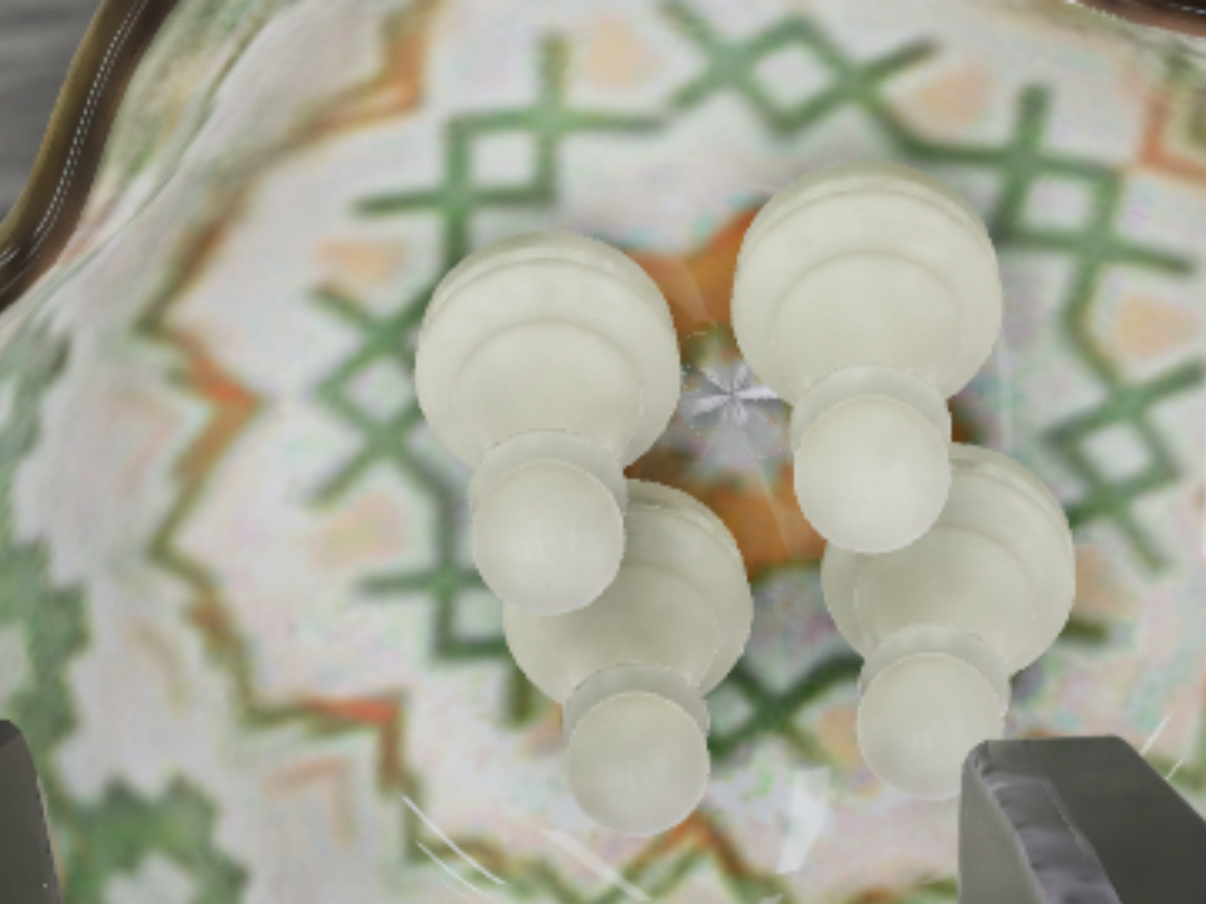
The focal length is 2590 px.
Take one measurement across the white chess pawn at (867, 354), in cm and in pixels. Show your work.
True span ≈ 1.5 cm
Endpoints: (730, 311), (965, 385)
Span in the image = sqrt((965 - 730)^2 + (385 - 311)^2) = 246 px
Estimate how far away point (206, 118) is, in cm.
13.2
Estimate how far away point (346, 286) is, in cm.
15.5
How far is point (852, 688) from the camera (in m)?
0.174
